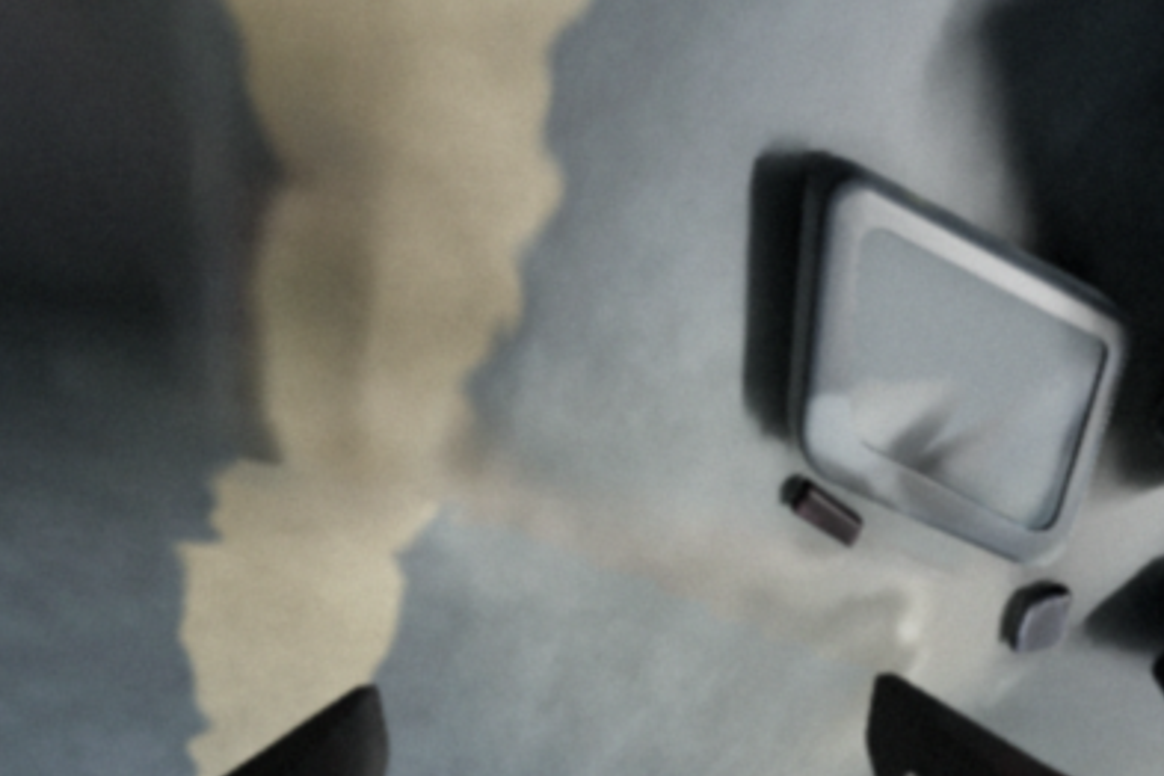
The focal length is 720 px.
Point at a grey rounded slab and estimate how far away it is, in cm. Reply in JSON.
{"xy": [907, 336], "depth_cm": 15.2}
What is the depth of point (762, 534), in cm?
21.0
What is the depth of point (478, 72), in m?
0.13
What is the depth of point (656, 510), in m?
0.20
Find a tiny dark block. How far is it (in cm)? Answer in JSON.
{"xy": [804, 499], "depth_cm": 19.3}
